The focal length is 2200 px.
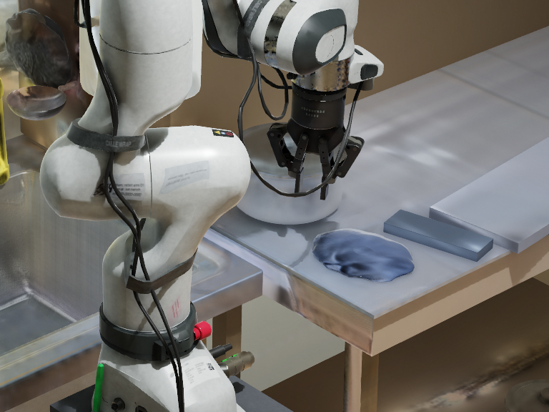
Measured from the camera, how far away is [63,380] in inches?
115.97

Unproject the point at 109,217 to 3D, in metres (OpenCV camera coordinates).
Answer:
(-0.200, 0.014, 2.659)

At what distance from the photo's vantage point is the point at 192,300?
120.86 inches

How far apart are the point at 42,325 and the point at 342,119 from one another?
656 millimetres

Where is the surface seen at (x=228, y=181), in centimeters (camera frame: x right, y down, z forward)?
(-5.6, -3.0, 265.7)

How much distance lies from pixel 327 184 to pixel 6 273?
1.993ft

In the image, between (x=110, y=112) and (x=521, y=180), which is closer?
(x=110, y=112)

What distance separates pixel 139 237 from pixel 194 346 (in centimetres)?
18.9

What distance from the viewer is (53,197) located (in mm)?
2638

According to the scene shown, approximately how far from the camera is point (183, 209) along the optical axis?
2658 mm

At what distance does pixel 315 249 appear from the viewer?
3.188 meters

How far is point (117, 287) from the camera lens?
2.714m

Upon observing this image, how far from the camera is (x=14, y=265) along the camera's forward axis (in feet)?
11.390

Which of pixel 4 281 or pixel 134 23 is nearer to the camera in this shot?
pixel 134 23

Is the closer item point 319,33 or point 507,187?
point 319,33

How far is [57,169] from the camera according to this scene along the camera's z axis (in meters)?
2.626

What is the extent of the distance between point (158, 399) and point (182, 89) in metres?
0.403
